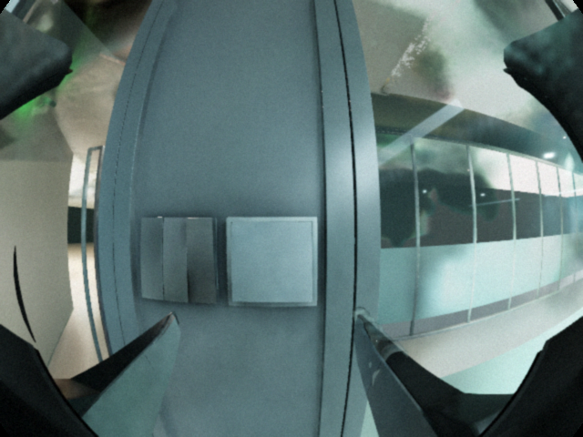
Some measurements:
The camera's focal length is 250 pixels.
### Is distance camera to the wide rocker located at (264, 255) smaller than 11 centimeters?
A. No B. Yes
A

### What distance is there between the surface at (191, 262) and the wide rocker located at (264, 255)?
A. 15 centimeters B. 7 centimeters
B

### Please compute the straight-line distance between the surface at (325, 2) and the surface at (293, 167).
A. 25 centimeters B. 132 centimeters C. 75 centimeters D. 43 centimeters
A

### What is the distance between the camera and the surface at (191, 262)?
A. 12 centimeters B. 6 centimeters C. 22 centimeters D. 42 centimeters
C

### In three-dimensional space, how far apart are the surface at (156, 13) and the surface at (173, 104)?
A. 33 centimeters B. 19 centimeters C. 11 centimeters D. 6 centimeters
B

